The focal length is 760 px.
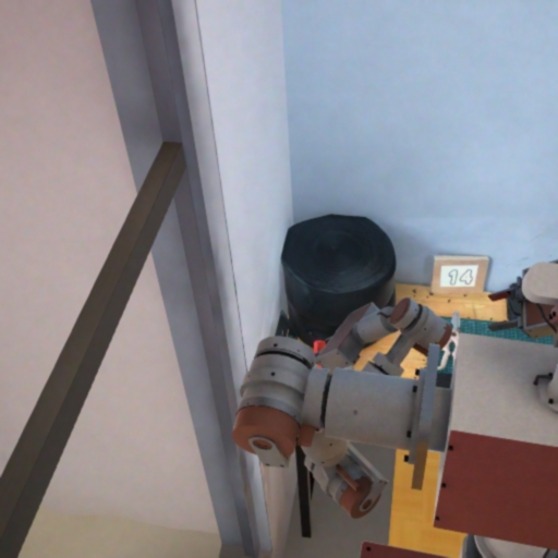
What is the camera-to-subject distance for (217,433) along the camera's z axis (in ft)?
5.582

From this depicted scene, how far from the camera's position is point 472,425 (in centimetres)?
95.7

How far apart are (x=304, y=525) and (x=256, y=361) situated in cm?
135.4

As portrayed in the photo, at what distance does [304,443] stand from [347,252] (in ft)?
2.582

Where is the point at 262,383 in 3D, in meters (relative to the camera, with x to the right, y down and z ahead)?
(-0.024, 0.150, 1.093)

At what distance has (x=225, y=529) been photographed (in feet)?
6.705

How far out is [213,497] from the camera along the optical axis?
75.81 inches

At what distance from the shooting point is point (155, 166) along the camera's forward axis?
3.391 ft

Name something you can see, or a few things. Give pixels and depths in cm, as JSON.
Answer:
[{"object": "black roll", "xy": [358, 252], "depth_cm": 178.7}, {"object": "wooden sign board", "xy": [452, 267], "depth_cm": 191.6}]

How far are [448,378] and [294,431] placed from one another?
2.652 feet

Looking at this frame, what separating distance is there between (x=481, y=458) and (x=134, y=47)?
717 mm

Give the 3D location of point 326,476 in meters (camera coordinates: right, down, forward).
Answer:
(0.088, 0.367, 1.401)

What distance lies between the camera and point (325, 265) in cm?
176.1

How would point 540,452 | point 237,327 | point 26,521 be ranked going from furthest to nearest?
point 237,327, point 540,452, point 26,521

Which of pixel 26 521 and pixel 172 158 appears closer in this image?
pixel 26 521

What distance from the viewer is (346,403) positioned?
41.69 inches

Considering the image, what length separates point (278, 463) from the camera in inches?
43.87

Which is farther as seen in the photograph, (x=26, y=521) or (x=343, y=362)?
(x=343, y=362)
